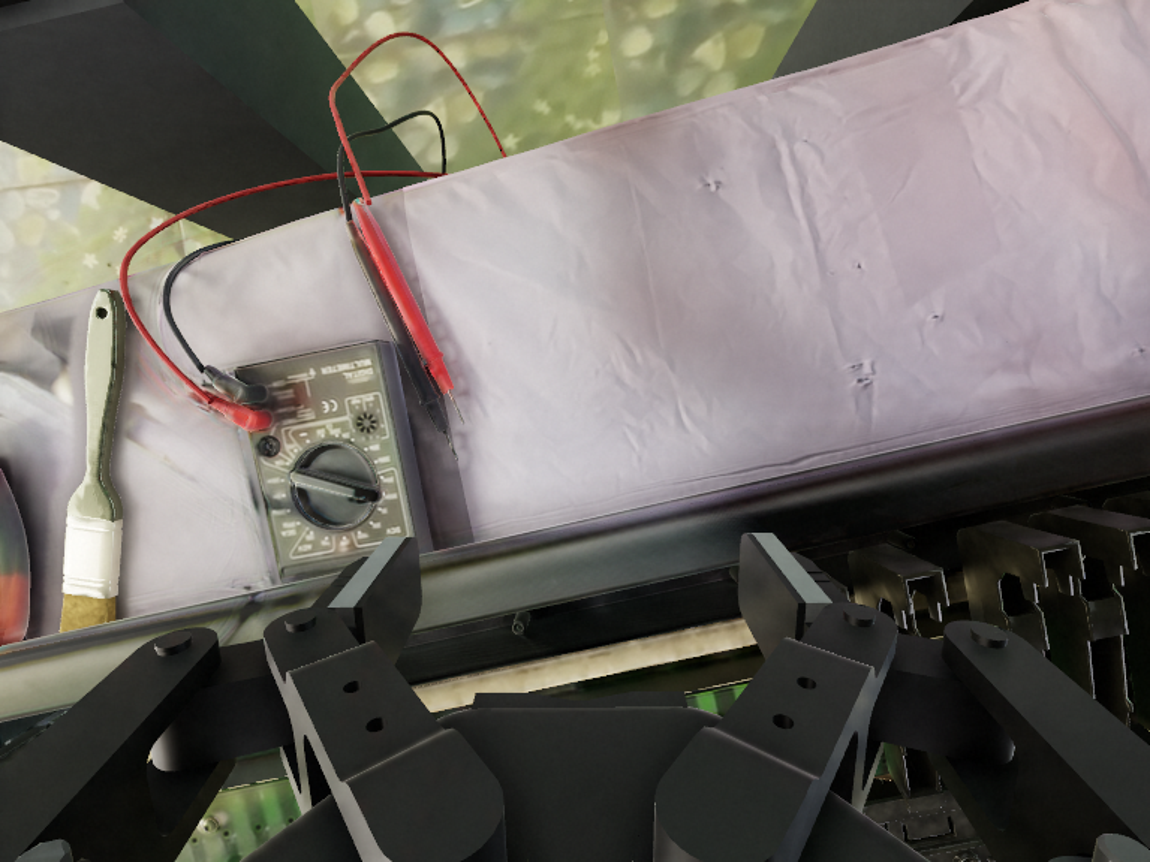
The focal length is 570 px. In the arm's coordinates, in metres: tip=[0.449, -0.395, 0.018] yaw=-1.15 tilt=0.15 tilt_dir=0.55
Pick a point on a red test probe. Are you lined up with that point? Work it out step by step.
Red test probe: at (381, 249)
Where the gripper would land: (583, 488)
Offset right in the picture ~ -0.088 m
Offset up in the picture ~ 0.109 m
Picture right, in the arm's axes = (cos(yaw), sin(yaw)) = (cos(-1.15), sin(-1.15)) = (0.408, -0.913)
Picture up, in the arm's axes = (-sin(yaw), cos(yaw)) = (0.913, 0.408)
Move = offset right * picture right + offset up * picture up = -0.088 * (0.408, -0.913) + 0.109 * (0.913, 0.408) = (0.064, 0.125) m
Target = tip + move = (0.449, -0.395) + (0.064, 0.125) = (0.513, -0.270) m
Length of the move = sqrt(0.064**2 + 0.125**2) = 0.140 m
Lined up (within 0.02 m)? 0.140 >= 0.02, so no
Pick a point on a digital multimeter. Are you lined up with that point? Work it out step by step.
Digital multimeter: at (331, 455)
Where the gripper would land: (583, 488)
Offset right in the picture ~ -0.109 m
Offset up in the picture ~ 0.019 m
Picture right, in the arm's axes = (cos(yaw), sin(yaw)) = (cos(-1.15), sin(-1.15)) = (0.408, -0.913)
Picture up, in the arm's axes = (-sin(yaw), cos(yaw)) = (0.913, 0.408)
Move = offset right * picture right + offset up * picture up = -0.109 * (0.408, -0.913) + 0.019 * (0.913, 0.408) = (-0.027, 0.107) m
Target = tip + move = (0.449, -0.395) + (-0.027, 0.107) = (0.422, -0.288) m
Length of the move = sqrt((-0.027)**2 + 0.107**2) = 0.110 m
Lined up (within 0.02 m)? 0.110 >= 0.02, so no
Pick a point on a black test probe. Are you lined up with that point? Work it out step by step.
Black test probe: at (376, 276)
Where the gripper would land: (583, 488)
Offset right in the picture ~ -0.090 m
Offset up in the picture ~ 0.098 m
Picture right, in the arm's axes = (cos(yaw), sin(yaw)) = (cos(-1.15), sin(-1.15)) = (0.408, -0.913)
Picture up, in the arm's axes = (-sin(yaw), cos(yaw)) = (0.913, 0.408)
Move = offset right * picture right + offset up * picture up = -0.090 * (0.408, -0.913) + 0.098 * (0.913, 0.408) = (0.053, 0.122) m
Target = tip + move = (0.449, -0.395) + (0.053, 0.122) = (0.502, -0.273) m
Length of the move = sqrt(0.053**2 + 0.122**2) = 0.133 m
Lined up (within 0.02 m)? 0.133 >= 0.02, so no
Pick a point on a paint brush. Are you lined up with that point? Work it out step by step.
Paint brush: at (96, 591)
Where the gripper would land: (583, 488)
Offset right in the picture ~ -0.228 m
Offset up in the picture ~ -0.045 m
Picture right, in the arm's axes = (cos(yaw), sin(yaw)) = (cos(-1.15), sin(-1.15)) = (0.408, -0.913)
Picture up, in the arm's axes = (-sin(yaw), cos(yaw)) = (0.913, 0.408)
Move = offset right * picture right + offset up * picture up = -0.228 * (0.408, -0.913) + (-0.045) * (0.913, 0.408) = (-0.134, 0.190) m
Target = tip + move = (0.449, -0.395) + (-0.134, 0.190) = (0.315, -0.205) m
Length of the move = sqrt((-0.134)**2 + 0.190**2) = 0.232 m
Lined up (within 0.02 m)? 0.232 >= 0.02, so no
